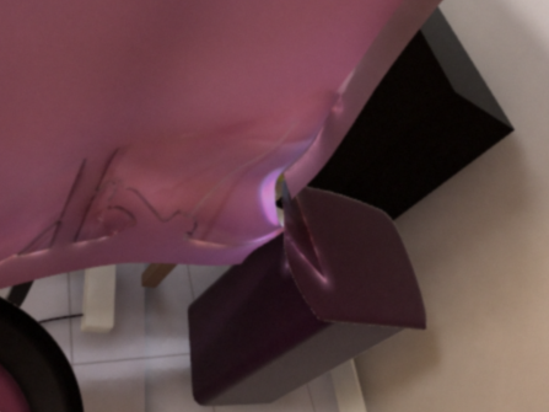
[request] I'd like the distance from the camera to point (515, 71).
[reply] About 1073 millimeters.
[request] I'd like the distance from the camera to point (402, 369).
[reply] About 1159 millimeters.
[request] I'd like the distance from the camera to the dark purple container at pixel (338, 274).
[reply] About 806 millimeters.
[request] I'd like the distance from the camera to point (502, 279).
[reply] About 989 millimeters.
[request] I'd like the distance from the camera to point (305, 236).
[reply] About 816 millimeters.
